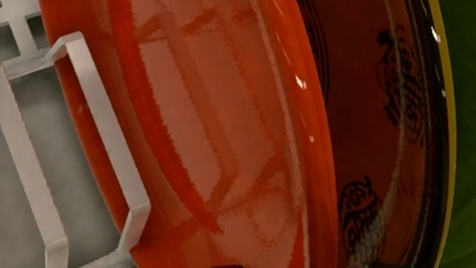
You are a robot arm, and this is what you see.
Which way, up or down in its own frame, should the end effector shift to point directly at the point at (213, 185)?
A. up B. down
B
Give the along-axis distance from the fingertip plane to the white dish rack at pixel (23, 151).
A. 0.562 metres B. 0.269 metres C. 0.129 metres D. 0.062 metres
D
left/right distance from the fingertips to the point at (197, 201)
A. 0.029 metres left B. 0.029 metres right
A
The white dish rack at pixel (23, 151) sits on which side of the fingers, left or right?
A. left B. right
A
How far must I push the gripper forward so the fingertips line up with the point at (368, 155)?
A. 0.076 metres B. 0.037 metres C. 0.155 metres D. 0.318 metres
B
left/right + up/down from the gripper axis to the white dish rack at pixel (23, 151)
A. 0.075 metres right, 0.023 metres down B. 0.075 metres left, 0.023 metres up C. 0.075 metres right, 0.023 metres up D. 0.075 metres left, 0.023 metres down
D
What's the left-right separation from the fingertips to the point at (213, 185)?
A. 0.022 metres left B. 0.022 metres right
A
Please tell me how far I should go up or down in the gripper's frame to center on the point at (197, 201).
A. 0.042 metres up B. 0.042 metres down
B
